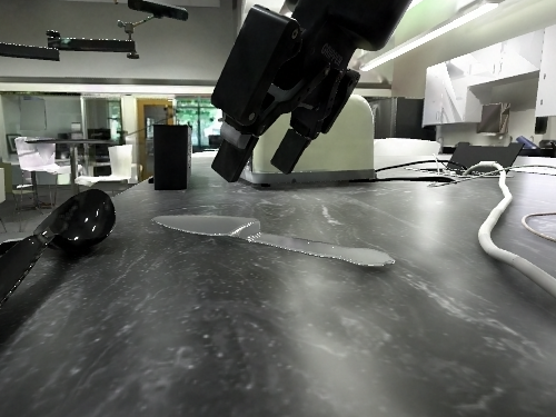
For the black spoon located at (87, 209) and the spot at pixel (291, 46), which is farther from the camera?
The black spoon located at (87, 209).

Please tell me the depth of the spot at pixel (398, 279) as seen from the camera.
Its depth is about 20.0 cm.

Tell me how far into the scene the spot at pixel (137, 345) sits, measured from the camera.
It's roughly 12.7 cm from the lens.

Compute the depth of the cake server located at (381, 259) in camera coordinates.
Approximately 21.4 cm.

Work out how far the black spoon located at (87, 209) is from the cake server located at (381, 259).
Just about 24.7 cm.

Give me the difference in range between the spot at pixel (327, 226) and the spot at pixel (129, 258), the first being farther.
I'd say 9.9 cm.

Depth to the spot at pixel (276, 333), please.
Its depth is about 14.1 cm.

